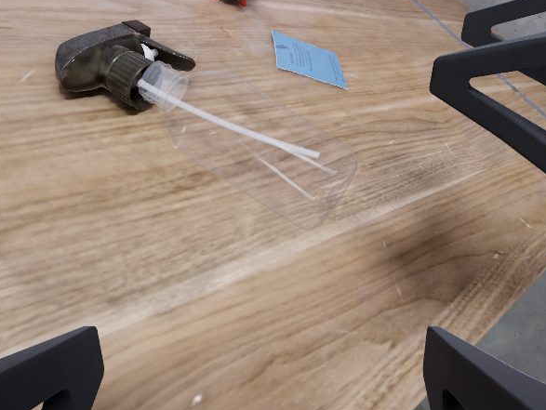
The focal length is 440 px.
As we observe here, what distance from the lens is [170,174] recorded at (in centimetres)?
27.6

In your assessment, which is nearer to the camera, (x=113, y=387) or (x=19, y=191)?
(x=113, y=387)

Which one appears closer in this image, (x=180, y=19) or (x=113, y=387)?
(x=113, y=387)

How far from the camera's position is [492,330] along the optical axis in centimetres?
104.2

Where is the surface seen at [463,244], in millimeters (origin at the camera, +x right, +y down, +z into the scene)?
(157, 32, 349)

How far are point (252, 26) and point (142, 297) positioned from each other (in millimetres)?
324

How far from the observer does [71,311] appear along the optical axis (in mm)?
202

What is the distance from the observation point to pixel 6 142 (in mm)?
245

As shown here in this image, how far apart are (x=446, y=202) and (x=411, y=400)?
19.5 centimetres

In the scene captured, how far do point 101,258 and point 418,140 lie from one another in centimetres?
32.4

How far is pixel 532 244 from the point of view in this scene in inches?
15.39

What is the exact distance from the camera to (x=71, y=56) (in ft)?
0.90

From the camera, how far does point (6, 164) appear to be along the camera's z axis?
9.34 inches

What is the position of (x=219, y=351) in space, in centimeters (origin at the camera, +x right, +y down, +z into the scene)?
(-2.6, 7.1, 21.5)

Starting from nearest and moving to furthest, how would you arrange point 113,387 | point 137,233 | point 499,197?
1. point 113,387
2. point 137,233
3. point 499,197

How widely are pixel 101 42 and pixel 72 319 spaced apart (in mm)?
173

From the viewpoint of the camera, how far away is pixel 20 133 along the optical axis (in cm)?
25.3
